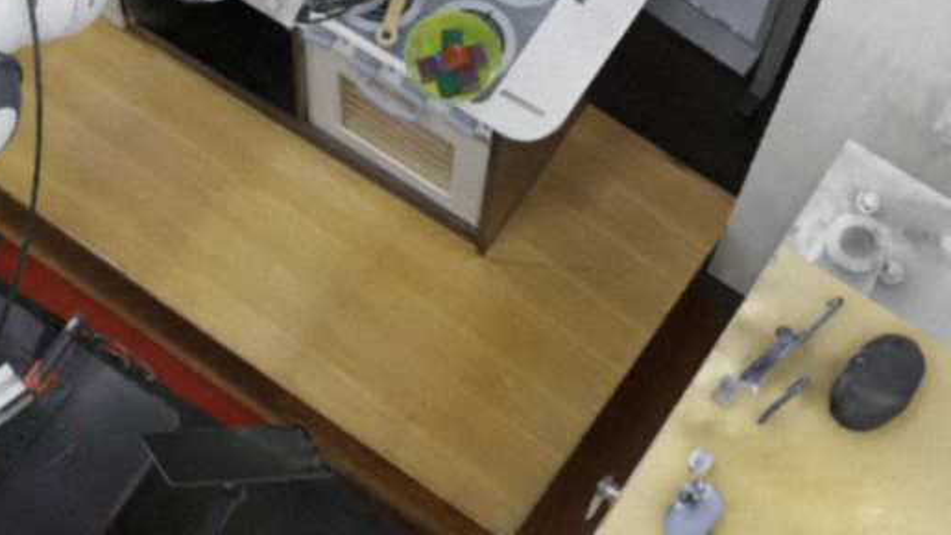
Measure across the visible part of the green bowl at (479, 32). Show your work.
Physical size ≈ 11.5 cm
Edges: (416, 84), (489, 26)
Size in the image = √((489 - 416)² + (84 - 26)²) = 93 px
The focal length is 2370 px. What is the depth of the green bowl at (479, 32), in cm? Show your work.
Distance from the camera = focal length × physical size / size in the image = 2370 × 11.5 / 93 = 293.1 cm
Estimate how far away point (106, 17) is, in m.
3.438
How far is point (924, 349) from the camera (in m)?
2.294
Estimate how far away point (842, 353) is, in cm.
229.2
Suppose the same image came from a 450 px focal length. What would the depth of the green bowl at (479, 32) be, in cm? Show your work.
Distance from the camera = focal length × physical size / size in the image = 450 × 11.5 / 93 = 55.6 cm
